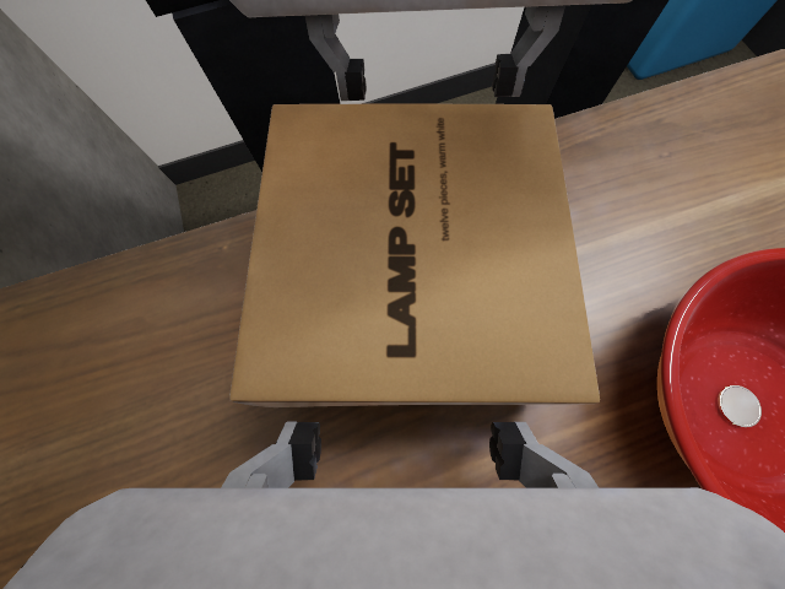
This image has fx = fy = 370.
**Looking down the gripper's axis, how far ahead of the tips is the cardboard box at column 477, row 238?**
About 26mm along the axis.

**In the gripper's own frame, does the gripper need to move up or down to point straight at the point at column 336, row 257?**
It's up in the gripper's frame.

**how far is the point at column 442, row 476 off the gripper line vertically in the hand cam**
A correction of 57mm down.

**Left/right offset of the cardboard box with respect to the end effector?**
Looks like 33mm to the right.

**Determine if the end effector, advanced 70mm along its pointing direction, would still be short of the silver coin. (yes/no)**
No

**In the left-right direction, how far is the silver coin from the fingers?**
204mm to the right, roughly.

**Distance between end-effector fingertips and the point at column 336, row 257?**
Around 86mm, I'd say.

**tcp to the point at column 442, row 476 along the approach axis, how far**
About 36mm, forward only.

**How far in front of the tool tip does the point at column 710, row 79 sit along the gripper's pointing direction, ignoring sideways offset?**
About 200mm.

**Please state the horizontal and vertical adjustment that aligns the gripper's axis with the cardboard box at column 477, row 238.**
Shift 33mm to the right and 85mm up.

